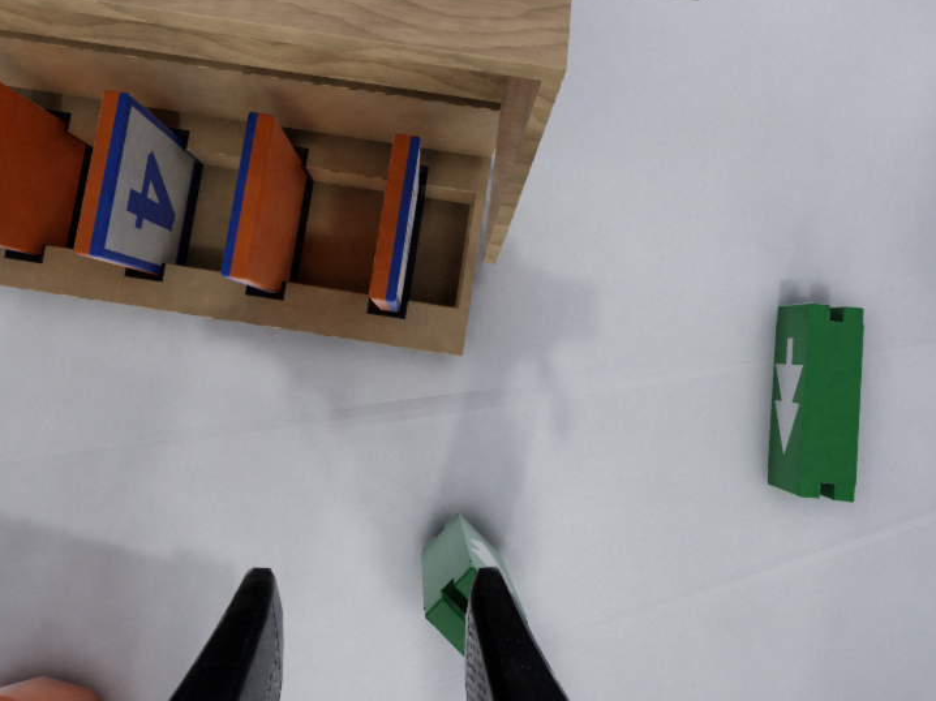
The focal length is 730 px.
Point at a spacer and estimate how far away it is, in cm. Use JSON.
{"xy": [821, 448], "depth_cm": 26.2}
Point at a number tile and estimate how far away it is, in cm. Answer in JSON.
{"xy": [387, 253], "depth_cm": 21.4}
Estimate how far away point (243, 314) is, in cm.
26.1
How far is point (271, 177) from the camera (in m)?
0.226
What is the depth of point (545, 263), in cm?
29.2
